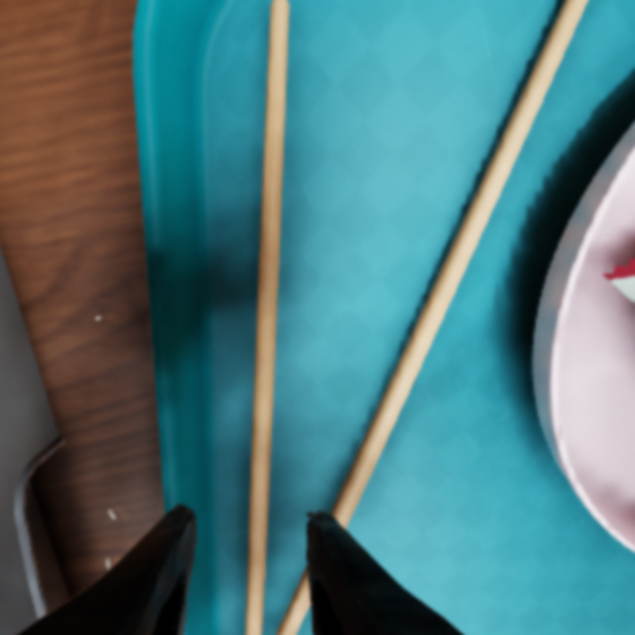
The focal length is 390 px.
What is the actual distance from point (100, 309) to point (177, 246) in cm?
3.9

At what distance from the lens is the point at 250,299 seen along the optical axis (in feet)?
0.419

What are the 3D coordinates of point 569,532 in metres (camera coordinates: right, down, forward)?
(0.095, 0.087, 0.162)

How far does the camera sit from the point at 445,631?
0.158ft

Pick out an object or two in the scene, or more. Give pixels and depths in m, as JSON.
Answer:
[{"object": "wooden chopstick", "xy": [278, 74], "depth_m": 0.116}]

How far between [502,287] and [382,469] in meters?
0.074

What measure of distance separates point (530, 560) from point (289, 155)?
178 millimetres

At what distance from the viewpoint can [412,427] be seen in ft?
0.473

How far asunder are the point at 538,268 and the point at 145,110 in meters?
0.126

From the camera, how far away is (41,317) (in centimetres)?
11.9

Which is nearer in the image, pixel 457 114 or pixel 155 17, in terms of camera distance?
pixel 155 17

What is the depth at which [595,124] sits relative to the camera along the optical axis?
0.461 feet

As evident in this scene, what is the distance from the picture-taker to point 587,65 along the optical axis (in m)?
0.138

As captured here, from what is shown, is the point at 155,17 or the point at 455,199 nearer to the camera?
the point at 155,17

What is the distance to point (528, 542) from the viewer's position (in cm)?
16.0

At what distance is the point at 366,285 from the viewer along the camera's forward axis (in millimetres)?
134

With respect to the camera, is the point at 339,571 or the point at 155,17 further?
the point at 155,17

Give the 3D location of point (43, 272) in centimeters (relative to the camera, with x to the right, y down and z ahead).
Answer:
(-9.4, -1.5, 11.8)
